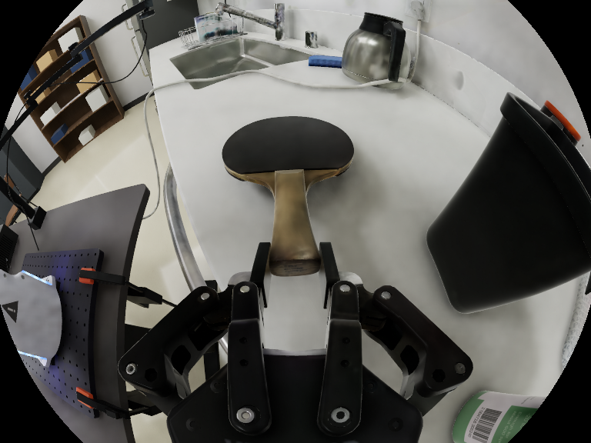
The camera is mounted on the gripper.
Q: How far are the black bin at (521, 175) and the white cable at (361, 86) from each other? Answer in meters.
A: 0.398
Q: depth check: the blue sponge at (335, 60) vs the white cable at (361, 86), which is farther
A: blue sponge
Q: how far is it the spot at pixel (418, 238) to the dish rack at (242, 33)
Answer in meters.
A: 1.328
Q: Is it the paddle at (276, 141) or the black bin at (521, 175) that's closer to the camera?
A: black bin
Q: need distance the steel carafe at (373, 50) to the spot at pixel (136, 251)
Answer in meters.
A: 1.551
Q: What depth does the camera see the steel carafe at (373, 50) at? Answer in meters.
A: 0.313
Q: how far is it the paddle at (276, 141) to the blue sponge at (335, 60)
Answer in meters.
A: 0.407
